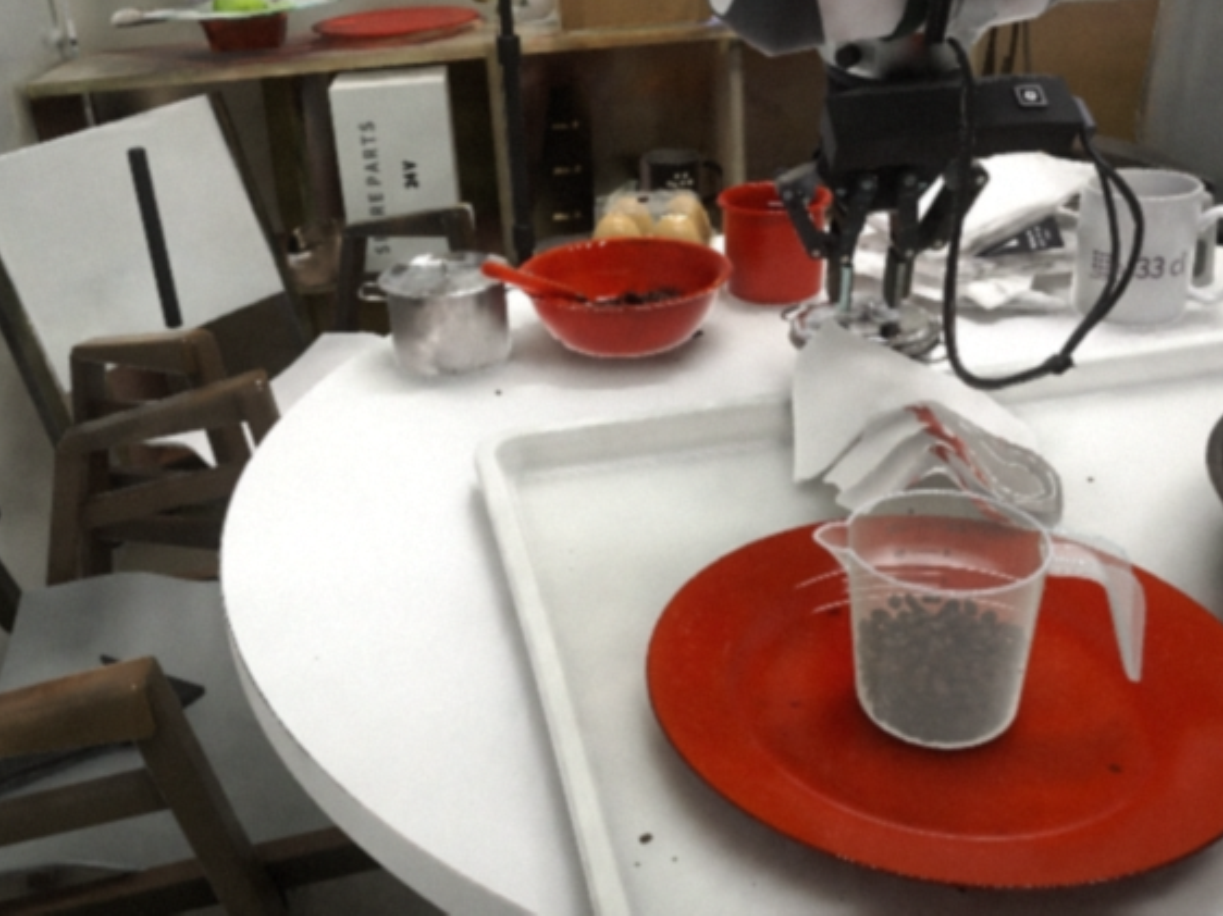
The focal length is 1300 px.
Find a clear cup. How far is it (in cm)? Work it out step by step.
Location: (917, 625)
Edge pixels: (853, 641), (1131, 565)
Apparent size = sqrt((1131 - 853)**2 + (641 - 565)**2) = 288 px
Actual size ~ 11.9 cm
Distance = focal length * actual size / apparent size = 1300 * 11.9 / 288 = 53.7 cm
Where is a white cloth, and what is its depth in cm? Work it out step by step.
Location: (858, 392)
Edge pixels: (792, 390), (1061, 520)
Apparent size = sqrt((1061 - 792)**2 + (520 - 390)**2) = 299 px
Actual size ~ 18.0 cm
Distance = focal length * actual size / apparent size = 1300 * 18.0 / 299 = 78.3 cm
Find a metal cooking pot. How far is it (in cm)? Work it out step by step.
Location: (466, 349)
Edge pixels: (438, 378), (439, 298)
Apparent size = sqrt((439 - 438)**2 + (378 - 298)**2) = 80 px
Actual size ~ 6.1 cm
Distance = focal length * actual size / apparent size = 1300 * 6.1 / 80 = 99.1 cm
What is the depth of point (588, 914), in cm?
48.4
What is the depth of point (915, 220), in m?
0.812
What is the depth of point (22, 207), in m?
1.633
